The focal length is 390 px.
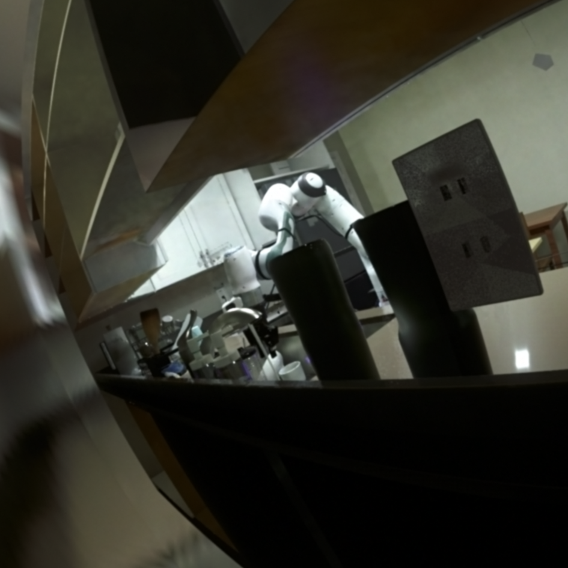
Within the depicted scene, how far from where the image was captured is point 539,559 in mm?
274

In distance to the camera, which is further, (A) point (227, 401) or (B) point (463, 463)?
(A) point (227, 401)

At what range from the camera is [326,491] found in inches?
21.48

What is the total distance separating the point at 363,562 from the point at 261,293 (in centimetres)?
79.9

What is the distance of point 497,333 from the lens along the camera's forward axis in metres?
0.575

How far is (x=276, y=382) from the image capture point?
520mm

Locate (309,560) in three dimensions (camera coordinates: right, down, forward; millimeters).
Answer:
(49, 627, 730)

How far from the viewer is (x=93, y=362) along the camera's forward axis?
2578 millimetres

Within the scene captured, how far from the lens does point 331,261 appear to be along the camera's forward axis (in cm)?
55.8

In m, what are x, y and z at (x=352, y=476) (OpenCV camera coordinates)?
(0.090, 0.258, 0.474)

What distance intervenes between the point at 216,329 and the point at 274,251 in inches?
12.02

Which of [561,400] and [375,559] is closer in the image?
[561,400]

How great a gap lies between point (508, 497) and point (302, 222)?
2.815m

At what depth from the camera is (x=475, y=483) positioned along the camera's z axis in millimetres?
289

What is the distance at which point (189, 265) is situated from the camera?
9.267 feet

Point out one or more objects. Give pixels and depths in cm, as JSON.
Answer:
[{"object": "brown wooden spatula", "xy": [152, 316], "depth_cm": 138.9}, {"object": "dark tumbler", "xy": [312, 274], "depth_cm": 53.9}]

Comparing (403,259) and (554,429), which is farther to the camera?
(403,259)

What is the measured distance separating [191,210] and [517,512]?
2899mm
